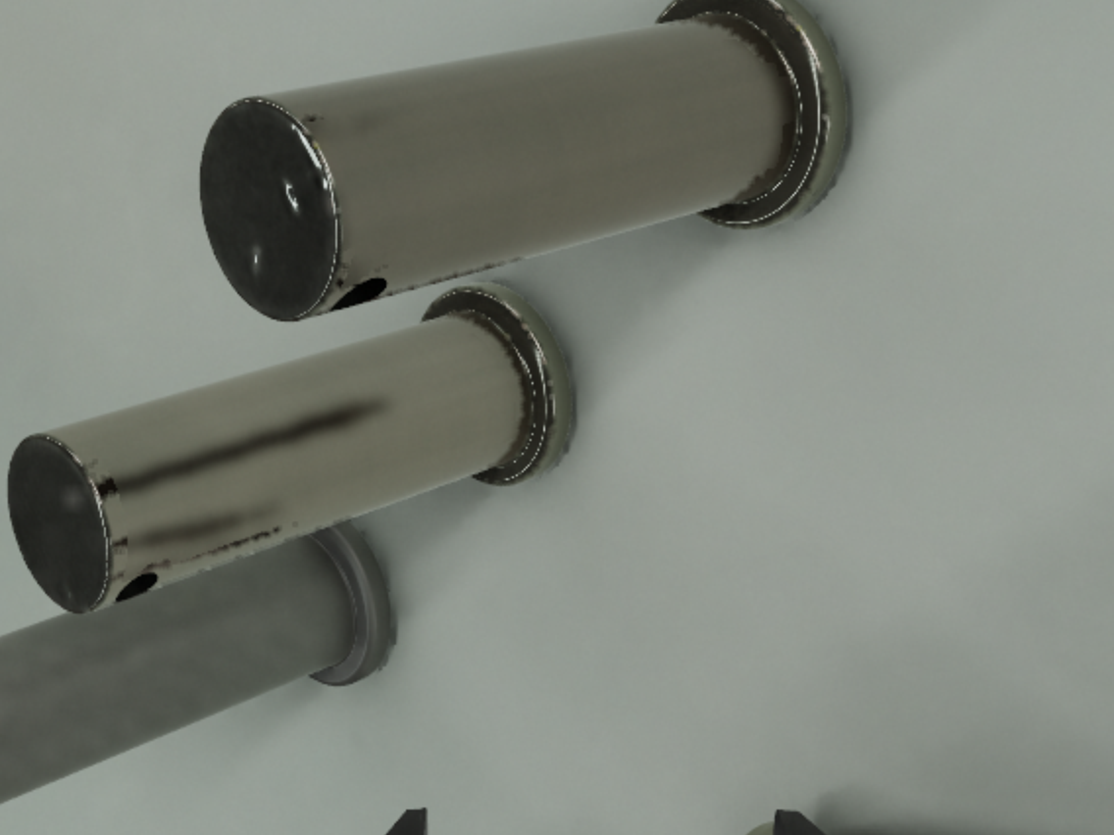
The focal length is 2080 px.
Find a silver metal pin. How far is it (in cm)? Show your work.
Pixel: (385, 438)
Opposite edges: (17, 541), (564, 359)
Span in pixels = sqrt((564 - 17)**2 + (541 - 359)**2) = 576 px
Physical span ~ 6.7 cm
Distance = focal length * physical span / span in pixels = 2080 * 6.7 / 576 = 24.2 cm
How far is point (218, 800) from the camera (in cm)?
33.2
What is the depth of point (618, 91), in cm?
19.5
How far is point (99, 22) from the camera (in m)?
0.307
